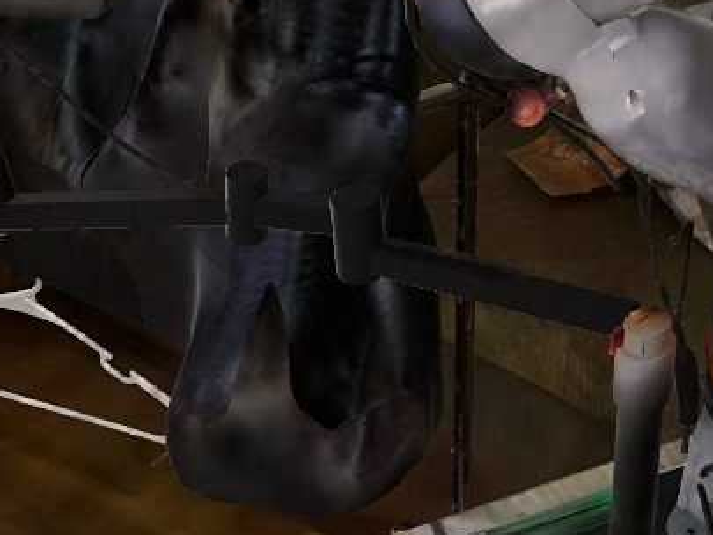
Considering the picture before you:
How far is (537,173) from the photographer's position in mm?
2854

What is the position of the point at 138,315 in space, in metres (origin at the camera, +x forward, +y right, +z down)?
(2.066, -0.203, 0.045)

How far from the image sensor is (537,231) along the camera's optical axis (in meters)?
2.793

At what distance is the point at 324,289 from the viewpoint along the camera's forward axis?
1.854 m

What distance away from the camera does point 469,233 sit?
2.422m

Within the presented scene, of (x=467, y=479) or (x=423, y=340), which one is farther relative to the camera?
(x=467, y=479)

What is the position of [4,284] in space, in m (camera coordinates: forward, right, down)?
(3.432, -0.544, 0.026)

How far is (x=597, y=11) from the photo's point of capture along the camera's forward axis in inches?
54.34

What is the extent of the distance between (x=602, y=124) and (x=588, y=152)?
4.55 inches

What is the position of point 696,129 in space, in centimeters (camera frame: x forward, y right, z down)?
(140.1, 21.5, -8.7)

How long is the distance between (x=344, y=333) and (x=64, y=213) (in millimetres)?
408

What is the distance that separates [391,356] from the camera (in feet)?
6.205

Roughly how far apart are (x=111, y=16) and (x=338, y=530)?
127.5 cm

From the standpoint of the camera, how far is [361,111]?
177.3 cm

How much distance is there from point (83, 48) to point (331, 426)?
416 mm

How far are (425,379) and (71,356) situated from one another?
61.30 inches

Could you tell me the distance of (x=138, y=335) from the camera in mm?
3319

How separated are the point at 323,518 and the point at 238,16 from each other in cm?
141.7

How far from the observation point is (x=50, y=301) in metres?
3.438

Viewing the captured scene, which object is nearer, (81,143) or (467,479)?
(81,143)
